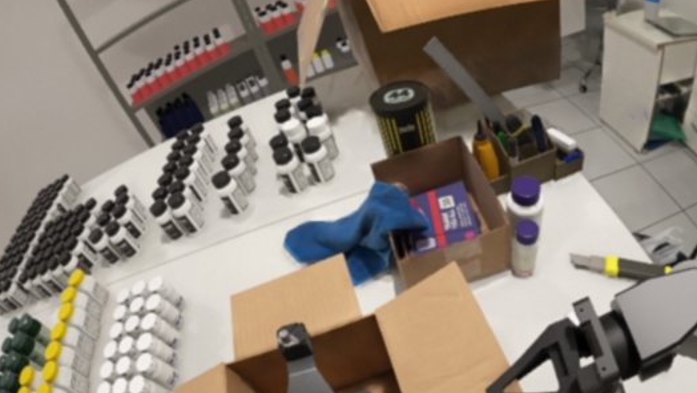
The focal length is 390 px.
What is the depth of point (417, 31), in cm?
74.6
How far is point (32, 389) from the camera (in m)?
0.570
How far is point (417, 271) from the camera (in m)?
0.527
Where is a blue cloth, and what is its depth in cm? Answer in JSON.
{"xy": [394, 212], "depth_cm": 55.6}
